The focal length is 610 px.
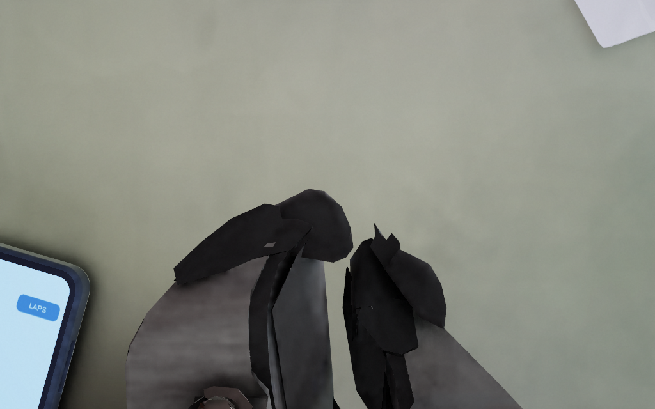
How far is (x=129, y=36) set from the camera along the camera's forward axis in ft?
0.84

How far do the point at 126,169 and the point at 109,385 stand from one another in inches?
3.53

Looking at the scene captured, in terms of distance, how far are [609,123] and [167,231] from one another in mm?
181

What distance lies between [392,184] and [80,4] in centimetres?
15.2

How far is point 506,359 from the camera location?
0.785 feet

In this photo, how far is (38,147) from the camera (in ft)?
0.85

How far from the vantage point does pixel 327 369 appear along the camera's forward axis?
4.53 inches

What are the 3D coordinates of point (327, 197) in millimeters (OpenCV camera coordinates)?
(0, -1, 101)

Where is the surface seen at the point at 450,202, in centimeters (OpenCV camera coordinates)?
(4.9, -0.1, 24.3)

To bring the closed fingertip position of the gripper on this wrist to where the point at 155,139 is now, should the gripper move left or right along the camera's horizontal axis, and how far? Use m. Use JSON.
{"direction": "left", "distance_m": 0.075}

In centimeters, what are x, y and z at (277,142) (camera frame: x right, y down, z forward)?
(-2.0, -2.5, 25.0)

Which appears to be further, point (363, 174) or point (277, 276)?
point (363, 174)

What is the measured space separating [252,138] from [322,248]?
167mm

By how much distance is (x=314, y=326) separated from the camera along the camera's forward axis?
0.10m

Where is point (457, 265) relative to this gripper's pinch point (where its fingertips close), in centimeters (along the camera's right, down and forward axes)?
(4.8, 1.1, 11.2)

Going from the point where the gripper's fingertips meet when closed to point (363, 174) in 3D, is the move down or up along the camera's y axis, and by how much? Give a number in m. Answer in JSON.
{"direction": "up", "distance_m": 0.025}

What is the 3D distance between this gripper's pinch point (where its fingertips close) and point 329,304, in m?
0.12

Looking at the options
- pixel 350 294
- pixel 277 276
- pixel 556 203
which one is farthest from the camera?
pixel 556 203

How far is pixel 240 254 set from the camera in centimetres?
8.9

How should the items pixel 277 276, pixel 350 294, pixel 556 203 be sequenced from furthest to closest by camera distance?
pixel 556 203 > pixel 350 294 > pixel 277 276

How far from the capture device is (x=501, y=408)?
0.09 m

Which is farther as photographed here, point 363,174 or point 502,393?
point 363,174

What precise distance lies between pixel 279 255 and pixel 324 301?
0.03 m

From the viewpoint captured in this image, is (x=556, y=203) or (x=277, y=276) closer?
(x=277, y=276)

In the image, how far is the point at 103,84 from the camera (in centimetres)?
25.8

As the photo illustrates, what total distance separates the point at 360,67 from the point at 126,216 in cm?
11.4

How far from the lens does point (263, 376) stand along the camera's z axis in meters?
0.08
